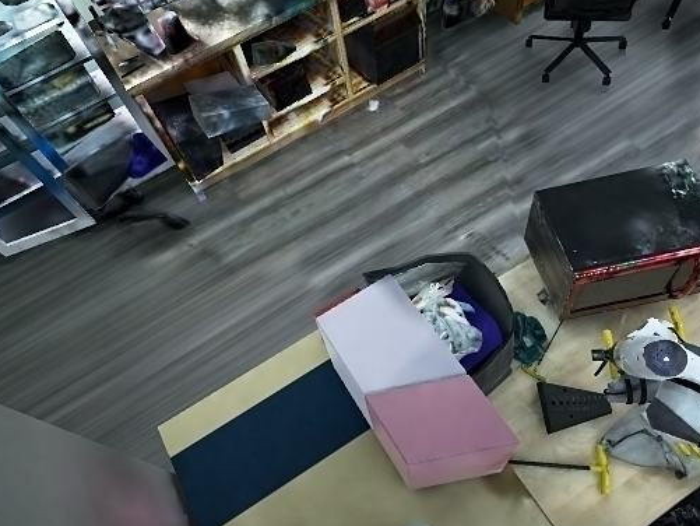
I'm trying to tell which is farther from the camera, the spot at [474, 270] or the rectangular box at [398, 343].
the spot at [474, 270]
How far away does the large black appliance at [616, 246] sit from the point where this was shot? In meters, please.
1.51 m
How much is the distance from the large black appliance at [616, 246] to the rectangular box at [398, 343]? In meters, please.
0.81 m
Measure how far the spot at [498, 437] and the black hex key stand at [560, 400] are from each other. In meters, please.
0.68 m
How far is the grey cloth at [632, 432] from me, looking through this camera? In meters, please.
1.48 m
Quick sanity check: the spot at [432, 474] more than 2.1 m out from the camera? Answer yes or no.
no
